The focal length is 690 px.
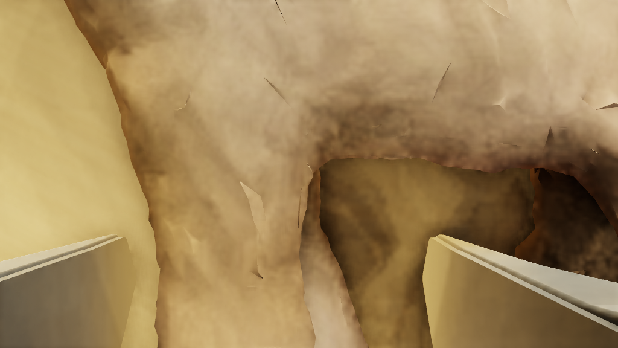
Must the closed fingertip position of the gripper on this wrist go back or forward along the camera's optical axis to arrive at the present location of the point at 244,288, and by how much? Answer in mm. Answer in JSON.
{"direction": "back", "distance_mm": 24}

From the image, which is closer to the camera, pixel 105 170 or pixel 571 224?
pixel 571 224

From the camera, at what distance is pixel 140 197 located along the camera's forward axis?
140mm

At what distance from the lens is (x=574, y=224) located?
0.370 feet

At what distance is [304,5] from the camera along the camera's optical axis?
86mm

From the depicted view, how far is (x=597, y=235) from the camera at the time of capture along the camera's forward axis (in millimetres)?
112

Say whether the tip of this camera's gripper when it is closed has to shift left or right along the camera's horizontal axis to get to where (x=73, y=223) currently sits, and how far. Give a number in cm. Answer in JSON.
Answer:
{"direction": "left", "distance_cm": 4.3}

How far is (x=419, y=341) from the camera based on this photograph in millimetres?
137

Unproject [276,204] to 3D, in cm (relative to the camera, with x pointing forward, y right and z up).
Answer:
(9.5, -0.5, -0.4)

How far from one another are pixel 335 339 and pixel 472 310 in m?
0.026

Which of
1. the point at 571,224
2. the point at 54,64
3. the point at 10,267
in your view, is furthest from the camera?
the point at 54,64

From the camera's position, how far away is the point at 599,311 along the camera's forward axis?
0.184ft

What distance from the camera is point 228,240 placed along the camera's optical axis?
0.095m

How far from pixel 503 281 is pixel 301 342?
3.7 centimetres

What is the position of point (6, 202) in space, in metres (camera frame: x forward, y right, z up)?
(0.142, -0.063, -0.006)

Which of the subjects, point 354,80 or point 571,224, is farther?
point 571,224

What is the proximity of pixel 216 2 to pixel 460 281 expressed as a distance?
0.050 m

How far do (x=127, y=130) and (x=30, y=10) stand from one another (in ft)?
0.195

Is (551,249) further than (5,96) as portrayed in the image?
No

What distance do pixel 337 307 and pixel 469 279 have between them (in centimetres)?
2.7

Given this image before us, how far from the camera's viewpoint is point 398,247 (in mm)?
136

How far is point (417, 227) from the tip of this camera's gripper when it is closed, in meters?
0.030

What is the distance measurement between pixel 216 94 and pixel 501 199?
0.222 ft

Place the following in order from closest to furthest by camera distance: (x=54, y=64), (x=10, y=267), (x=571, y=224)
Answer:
(x=10, y=267) < (x=571, y=224) < (x=54, y=64)

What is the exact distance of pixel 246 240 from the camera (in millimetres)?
95

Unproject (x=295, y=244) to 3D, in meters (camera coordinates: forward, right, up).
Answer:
(0.100, -0.002, -0.010)

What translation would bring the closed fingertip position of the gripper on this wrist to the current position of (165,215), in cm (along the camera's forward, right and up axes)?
(-2.4, -1.5, 0.9)
